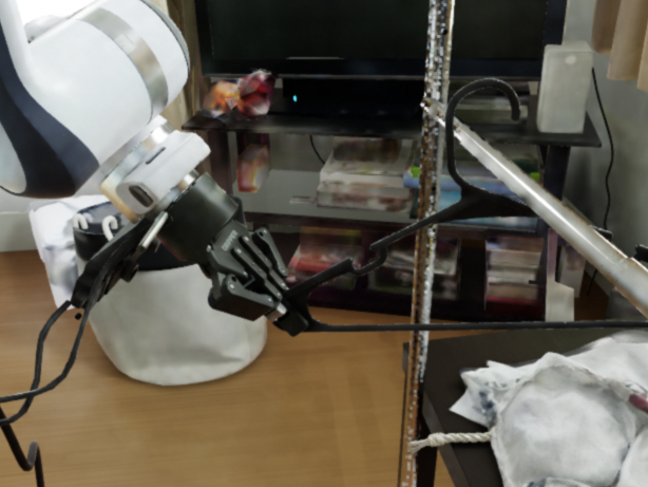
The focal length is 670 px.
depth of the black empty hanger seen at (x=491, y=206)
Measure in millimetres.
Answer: 560
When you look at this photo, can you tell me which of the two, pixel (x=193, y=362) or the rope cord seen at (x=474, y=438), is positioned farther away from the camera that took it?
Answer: pixel (x=193, y=362)
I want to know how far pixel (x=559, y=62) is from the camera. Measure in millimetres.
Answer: 1593
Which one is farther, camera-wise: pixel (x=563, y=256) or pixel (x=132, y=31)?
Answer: pixel (x=563, y=256)
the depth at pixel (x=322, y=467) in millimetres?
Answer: 1425
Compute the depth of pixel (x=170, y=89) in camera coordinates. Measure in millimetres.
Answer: 512
